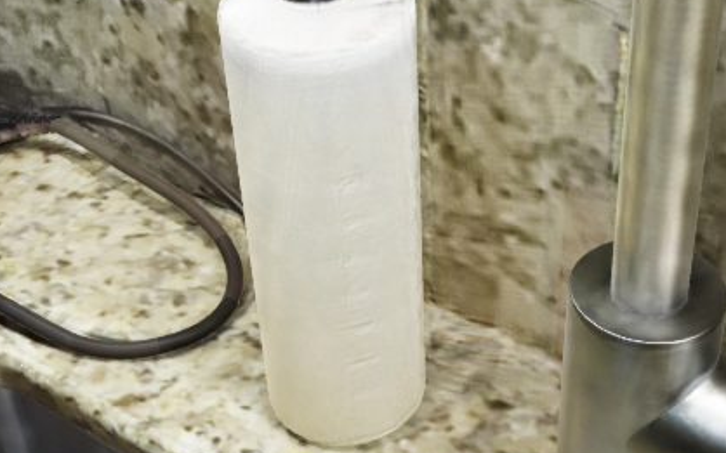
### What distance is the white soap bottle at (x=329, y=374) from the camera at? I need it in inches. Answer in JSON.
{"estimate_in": 17.7}

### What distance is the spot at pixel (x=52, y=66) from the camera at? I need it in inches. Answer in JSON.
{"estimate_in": 24.2}

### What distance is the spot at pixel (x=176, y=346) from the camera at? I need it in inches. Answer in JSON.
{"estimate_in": 20.3}

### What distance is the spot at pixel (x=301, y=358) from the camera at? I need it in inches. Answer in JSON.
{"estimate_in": 17.7}

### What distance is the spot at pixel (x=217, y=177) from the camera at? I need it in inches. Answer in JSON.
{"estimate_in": 22.8}

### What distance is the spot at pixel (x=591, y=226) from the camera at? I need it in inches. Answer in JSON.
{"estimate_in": 17.8}

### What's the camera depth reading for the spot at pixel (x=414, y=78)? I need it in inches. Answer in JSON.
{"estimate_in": 15.6}

